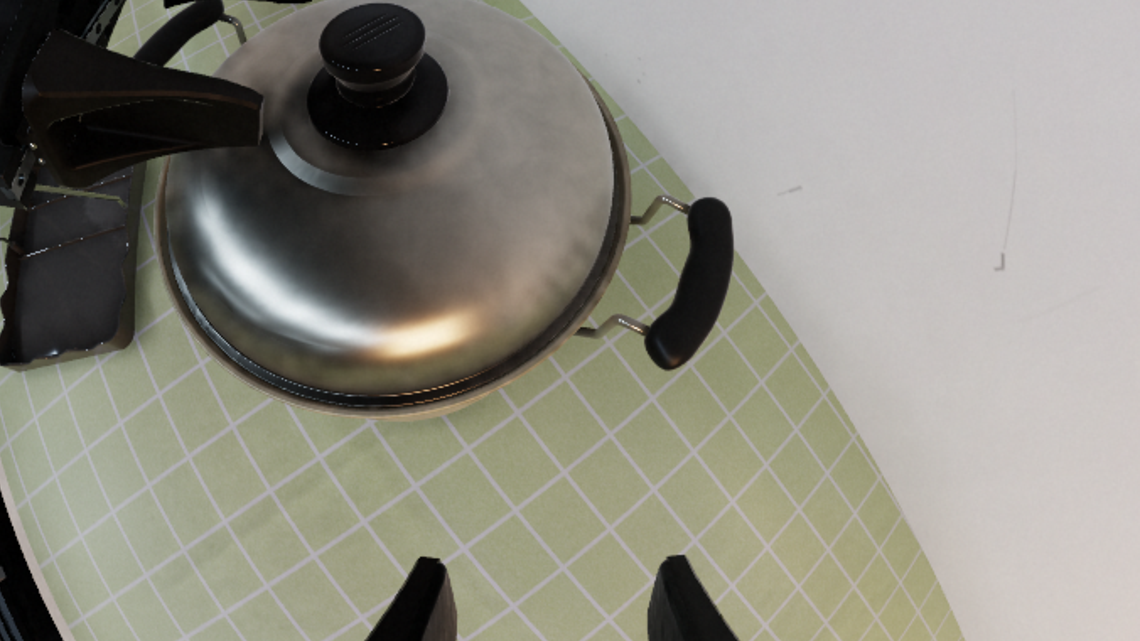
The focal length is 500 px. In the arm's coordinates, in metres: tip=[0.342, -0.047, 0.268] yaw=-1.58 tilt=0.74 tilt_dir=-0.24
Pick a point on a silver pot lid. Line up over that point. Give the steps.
Silver pot lid: pixel (328, 247)
Going straight down, the gripper lands at: (482, 512)
Offset right in the image ≈ -0.066 m
Offset up in the image ≈ 0.092 m
Image right, in the arm's axes = (cos(yaw), sin(yaw)) = (cos(-1.58), sin(-1.58)) = (-0.009, -1.000)
Image up, in the arm's axes = (-sin(yaw), cos(yaw)) = (1.000, -0.009)
Move = offset right * image right + offset up * image up = -0.066 * (-0.009, -1.000) + 0.092 * (1.000, -0.009) = (0.093, 0.065) m
New position = tip + move = (0.342, -0.047) + (0.093, 0.065) = (0.435, 0.018) m
Length of the move = sqrt(0.093^2 + 0.065^2) = 0.113 m
Lined up before the move (within 0.02 m)? 0.113 >= 0.02, so no
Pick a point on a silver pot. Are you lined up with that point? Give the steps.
Silver pot: pixel (695, 321)
Going straight down, the gripper lands at: (482, 512)
Offset right in the image ≈ 0.065 m
Offset up in the image ≈ 0.079 m
Image right, in the arm's axes = (cos(yaw), sin(yaw)) = (cos(-1.58), sin(-1.58)) = (-0.009, -1.000)
Image up, in the arm's axes = (-sin(yaw), cos(yaw)) = (1.000, -0.009)
Move = offset right * image right + offset up * image up = 0.065 * (-0.009, -1.000) + 0.079 * (1.000, -0.009) = (0.078, -0.066) m
New position = tip + move = (0.342, -0.047) + (0.078, -0.066) = (0.420, -0.113) m
Length of the move = sqrt(0.078^2 + (-0.066)^2) = 0.102 m
Lined up (within 0.02 m)? 0.102 >= 0.02, so no
